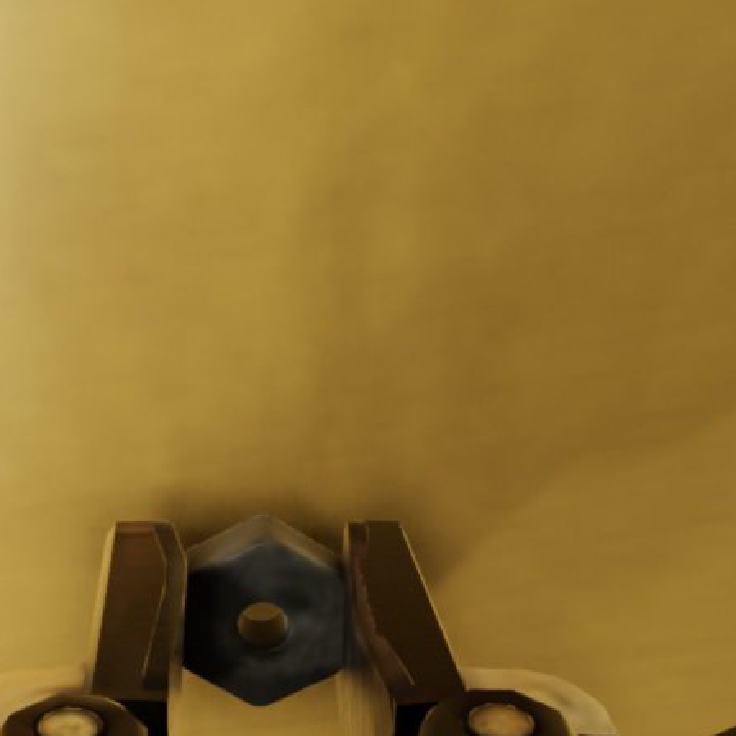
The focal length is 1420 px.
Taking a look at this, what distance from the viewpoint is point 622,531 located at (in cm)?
16.8

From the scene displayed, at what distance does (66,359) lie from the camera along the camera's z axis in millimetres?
154

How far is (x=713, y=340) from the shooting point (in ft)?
0.531

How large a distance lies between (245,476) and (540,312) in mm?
37

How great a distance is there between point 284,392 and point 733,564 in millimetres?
57

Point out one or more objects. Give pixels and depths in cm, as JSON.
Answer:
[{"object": "hex nut", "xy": [281, 579], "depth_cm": 14.6}]

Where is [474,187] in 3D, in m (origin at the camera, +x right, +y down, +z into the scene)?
(0.011, -0.019, 0.153)

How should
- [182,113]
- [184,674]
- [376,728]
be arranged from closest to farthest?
[376,728], [182,113], [184,674]

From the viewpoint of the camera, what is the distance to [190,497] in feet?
0.528

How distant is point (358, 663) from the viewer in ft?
0.447

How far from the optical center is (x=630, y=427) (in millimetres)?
164

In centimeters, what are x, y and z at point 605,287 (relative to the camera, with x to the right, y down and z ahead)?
(2.5, -0.9, 15.8)

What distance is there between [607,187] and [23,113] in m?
0.062

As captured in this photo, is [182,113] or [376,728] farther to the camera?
[182,113]

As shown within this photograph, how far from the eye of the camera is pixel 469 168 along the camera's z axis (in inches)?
6.00

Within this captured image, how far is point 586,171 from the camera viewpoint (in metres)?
0.154

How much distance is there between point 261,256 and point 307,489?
0.092ft

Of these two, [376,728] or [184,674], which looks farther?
[184,674]
